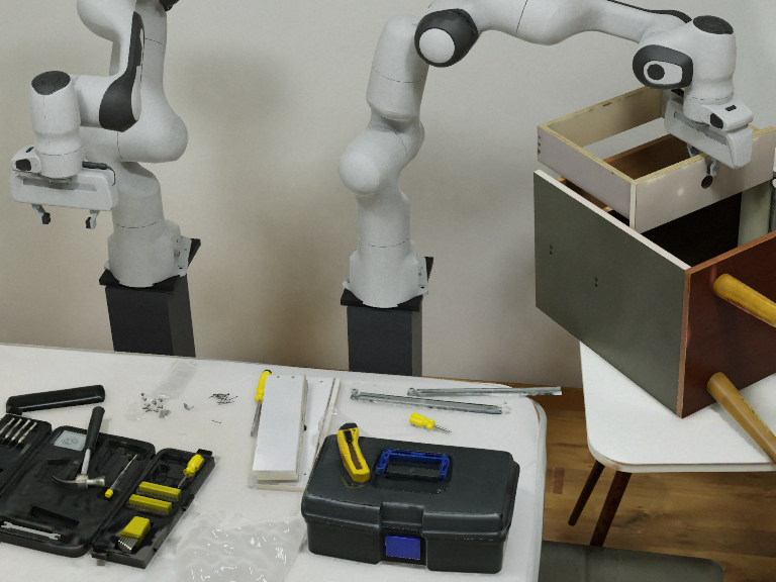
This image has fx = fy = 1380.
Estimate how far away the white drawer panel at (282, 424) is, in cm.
269.4
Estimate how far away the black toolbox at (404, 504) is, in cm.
236.1
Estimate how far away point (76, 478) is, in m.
2.56
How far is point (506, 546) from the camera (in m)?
2.43
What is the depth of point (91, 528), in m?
2.47
